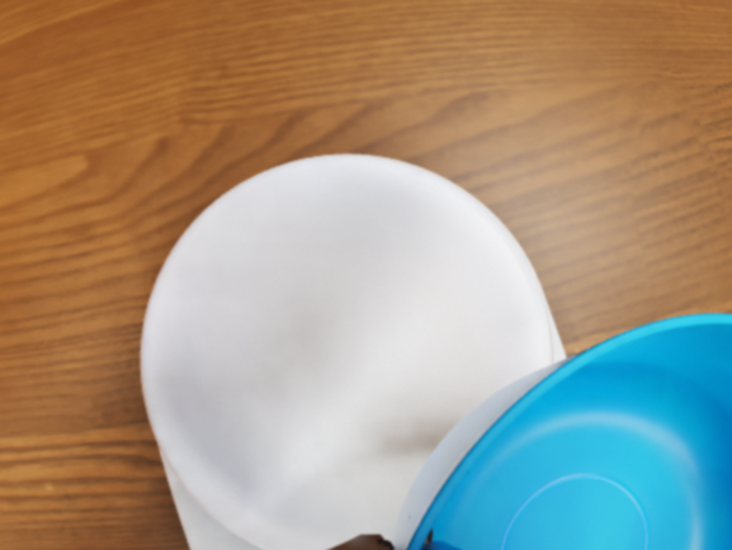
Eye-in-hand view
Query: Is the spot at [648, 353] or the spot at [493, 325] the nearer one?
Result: spot at [648, 353]
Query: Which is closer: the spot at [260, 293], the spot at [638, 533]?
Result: spot at [638, 533]
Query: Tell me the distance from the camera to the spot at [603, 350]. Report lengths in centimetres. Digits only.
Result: 5.9
